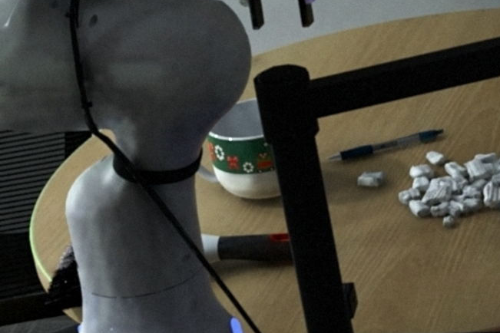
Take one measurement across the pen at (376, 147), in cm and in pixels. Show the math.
True size: about 14.3 cm
Opposite edges: (326, 159), (443, 132)
Apparent size = sqrt((443 - 326)^2 + (159 - 132)^2) = 120 px
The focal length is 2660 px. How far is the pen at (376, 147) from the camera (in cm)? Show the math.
Distance from the camera = focal length * true size / apparent size = 2660 * 14.3 / 120 = 317.0 cm
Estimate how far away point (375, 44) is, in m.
3.439
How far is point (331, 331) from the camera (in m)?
1.891
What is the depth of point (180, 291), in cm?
226.6
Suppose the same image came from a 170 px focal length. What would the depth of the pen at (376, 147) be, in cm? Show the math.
Distance from the camera = focal length * true size / apparent size = 170 * 14.3 / 120 = 20.3 cm
